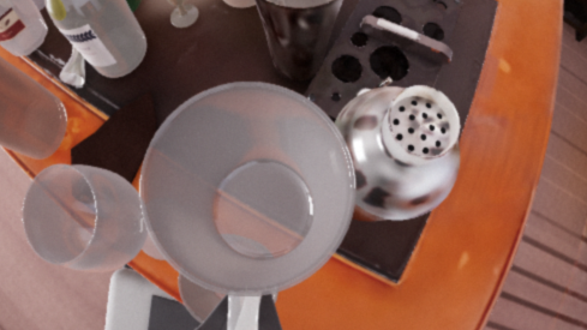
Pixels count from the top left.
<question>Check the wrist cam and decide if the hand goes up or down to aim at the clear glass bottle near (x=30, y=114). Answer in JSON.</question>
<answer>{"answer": "up"}</answer>
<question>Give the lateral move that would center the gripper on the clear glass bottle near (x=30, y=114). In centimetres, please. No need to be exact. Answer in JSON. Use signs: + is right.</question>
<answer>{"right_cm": -28}</answer>
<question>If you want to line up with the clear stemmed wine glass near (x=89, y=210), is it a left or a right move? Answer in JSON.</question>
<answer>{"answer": "left"}</answer>
